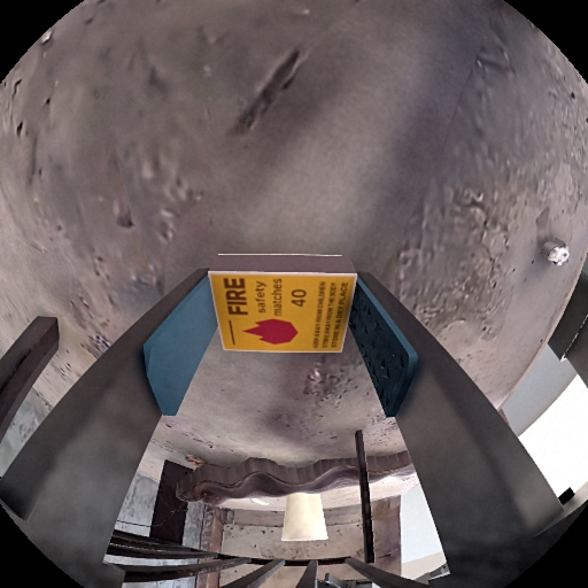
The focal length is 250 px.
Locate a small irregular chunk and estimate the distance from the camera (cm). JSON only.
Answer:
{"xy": [550, 249], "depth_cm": 9.5}

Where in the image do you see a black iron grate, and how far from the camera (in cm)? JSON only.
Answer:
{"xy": [170, 538], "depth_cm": 20.2}

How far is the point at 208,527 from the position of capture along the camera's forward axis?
21.58 inches

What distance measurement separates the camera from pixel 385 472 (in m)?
0.246

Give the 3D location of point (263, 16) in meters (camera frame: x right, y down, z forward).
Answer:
(-0.012, -0.106, 0.051)

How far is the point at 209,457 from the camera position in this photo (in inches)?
10.84

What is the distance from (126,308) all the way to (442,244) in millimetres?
182

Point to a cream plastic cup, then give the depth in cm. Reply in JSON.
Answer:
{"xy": [311, 523], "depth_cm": 29.4}

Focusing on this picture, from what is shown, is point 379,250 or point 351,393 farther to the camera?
point 351,393

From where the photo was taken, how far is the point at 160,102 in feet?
0.229

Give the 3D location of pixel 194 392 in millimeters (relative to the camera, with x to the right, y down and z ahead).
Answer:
(-79, 78, 176)

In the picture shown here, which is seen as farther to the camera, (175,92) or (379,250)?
(379,250)

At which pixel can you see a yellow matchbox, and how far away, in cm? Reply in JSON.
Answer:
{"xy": [255, 287], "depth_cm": 8.0}

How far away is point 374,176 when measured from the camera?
9.2 centimetres

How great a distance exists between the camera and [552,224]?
0.313 ft

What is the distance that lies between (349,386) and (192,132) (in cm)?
18.2

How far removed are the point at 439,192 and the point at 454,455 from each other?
106mm

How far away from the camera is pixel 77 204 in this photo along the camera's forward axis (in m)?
0.090

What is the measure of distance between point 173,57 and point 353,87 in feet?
0.240

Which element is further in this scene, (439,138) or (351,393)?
(351,393)

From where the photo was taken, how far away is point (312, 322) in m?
0.088
